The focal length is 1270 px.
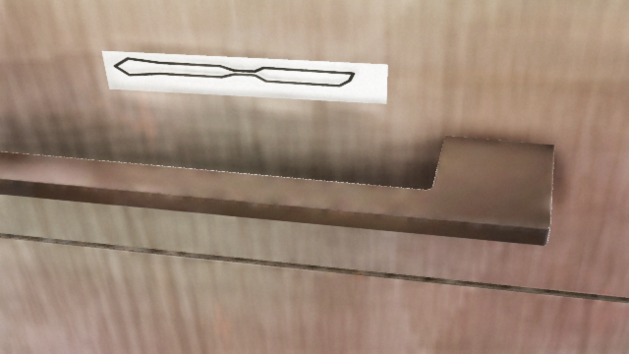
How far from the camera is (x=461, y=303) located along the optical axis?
0.469m

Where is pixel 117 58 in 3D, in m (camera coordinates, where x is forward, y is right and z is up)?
(0.390, -0.061, 0.036)

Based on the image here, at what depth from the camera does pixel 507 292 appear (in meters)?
0.459

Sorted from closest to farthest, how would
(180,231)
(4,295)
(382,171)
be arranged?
(382,171) → (180,231) → (4,295)

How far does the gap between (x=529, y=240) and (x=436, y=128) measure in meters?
0.046

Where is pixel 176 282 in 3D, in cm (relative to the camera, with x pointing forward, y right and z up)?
(48.7, -5.3, -4.0)

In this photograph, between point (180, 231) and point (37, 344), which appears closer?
point (180, 231)

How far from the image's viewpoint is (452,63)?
1.216ft

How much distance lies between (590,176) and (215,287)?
157 millimetres

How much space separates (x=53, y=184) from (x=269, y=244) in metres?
0.095

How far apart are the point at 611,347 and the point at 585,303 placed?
3.1 cm

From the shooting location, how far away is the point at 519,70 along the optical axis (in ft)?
1.209

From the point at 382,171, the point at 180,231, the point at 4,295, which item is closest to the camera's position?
the point at 382,171

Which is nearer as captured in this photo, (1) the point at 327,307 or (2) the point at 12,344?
(1) the point at 327,307

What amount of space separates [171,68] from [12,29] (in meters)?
0.050

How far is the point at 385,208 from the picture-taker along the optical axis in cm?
37.8

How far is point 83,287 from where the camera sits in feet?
1.640

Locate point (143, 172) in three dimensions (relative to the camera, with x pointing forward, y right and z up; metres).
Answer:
(0.390, -0.052, 0.001)

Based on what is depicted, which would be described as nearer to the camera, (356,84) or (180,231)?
(356,84)

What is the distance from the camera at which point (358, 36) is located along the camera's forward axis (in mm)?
368

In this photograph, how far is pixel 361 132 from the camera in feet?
1.314

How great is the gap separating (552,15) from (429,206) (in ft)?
0.222

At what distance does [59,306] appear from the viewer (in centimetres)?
51.4
